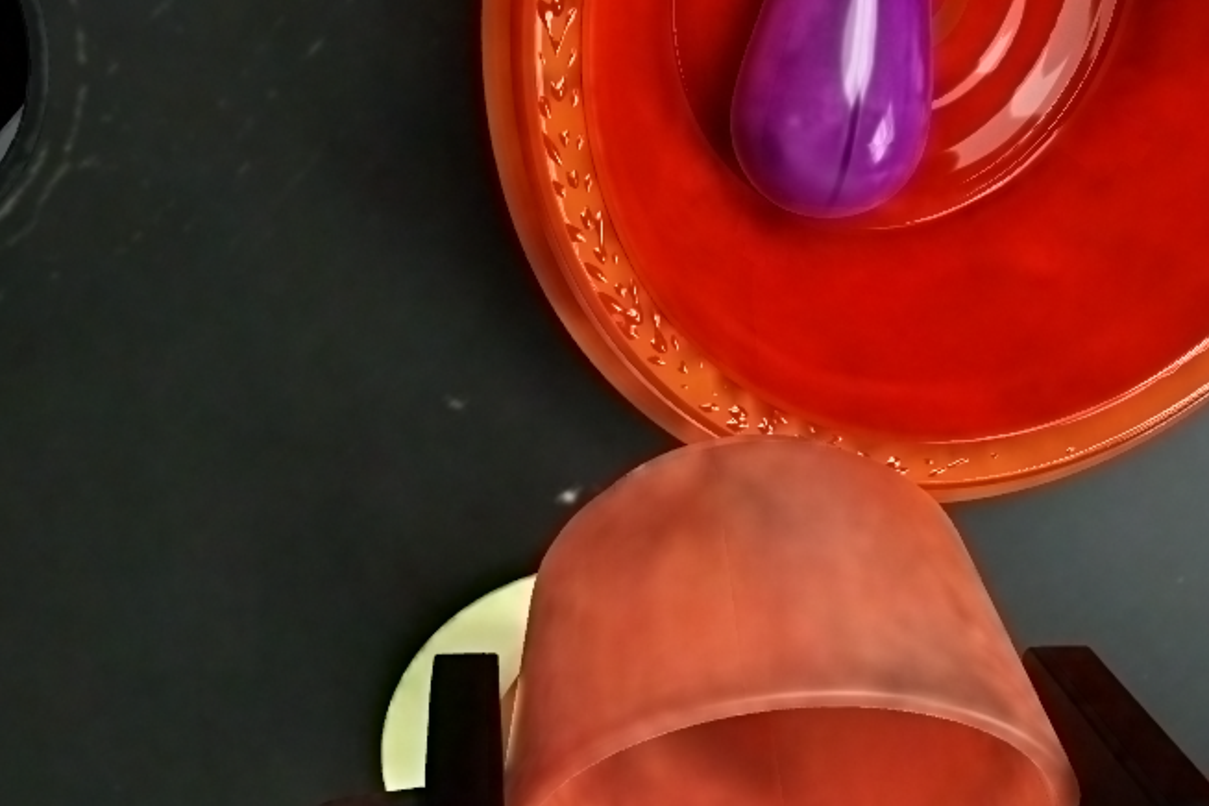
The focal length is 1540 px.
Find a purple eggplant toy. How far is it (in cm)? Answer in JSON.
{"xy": [854, 80], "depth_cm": 27.3}
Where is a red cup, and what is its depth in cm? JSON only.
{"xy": [738, 738], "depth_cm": 19.3}
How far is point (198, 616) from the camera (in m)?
0.34
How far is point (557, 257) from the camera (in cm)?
26.6
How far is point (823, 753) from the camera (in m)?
0.19
